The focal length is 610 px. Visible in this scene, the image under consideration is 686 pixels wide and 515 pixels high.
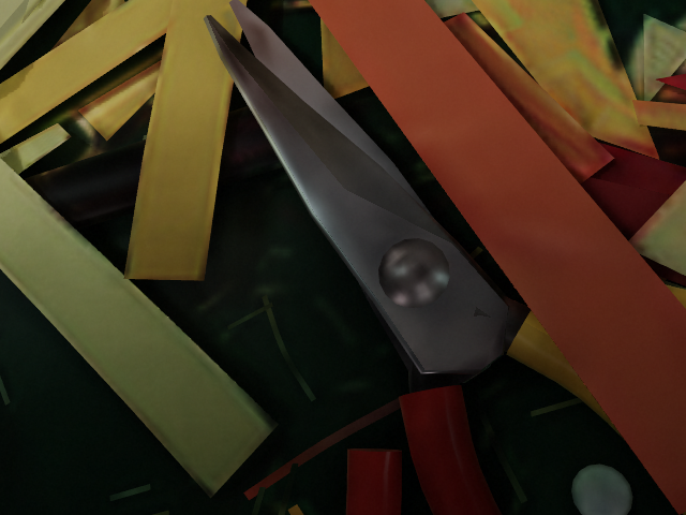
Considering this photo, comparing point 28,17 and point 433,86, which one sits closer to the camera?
point 433,86

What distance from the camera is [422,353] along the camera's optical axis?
0.353 feet

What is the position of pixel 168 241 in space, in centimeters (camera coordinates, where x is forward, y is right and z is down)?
(12.6, -3.6, -0.3)

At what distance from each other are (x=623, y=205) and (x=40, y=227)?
0.401 ft

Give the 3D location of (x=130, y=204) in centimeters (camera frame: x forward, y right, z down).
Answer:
(13.6, -4.7, -1.2)

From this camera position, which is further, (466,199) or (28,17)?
(28,17)

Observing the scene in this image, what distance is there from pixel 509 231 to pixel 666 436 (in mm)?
40

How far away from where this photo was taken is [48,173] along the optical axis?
0.144 meters

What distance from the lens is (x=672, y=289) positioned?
101 mm

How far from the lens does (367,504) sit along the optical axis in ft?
0.335

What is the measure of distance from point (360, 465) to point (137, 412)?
0.166ft

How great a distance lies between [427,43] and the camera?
0.125 meters

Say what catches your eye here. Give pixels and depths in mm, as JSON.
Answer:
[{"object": "long orange paper strip", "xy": [569, 234], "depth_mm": 105}, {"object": "pale strip", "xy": [191, 400], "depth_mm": 124}]

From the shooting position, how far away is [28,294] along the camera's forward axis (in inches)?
5.36

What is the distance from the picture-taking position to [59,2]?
0.158 meters

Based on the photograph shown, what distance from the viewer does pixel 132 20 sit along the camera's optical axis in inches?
6.00

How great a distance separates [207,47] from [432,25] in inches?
2.02

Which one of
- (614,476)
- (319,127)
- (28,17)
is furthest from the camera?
(28,17)
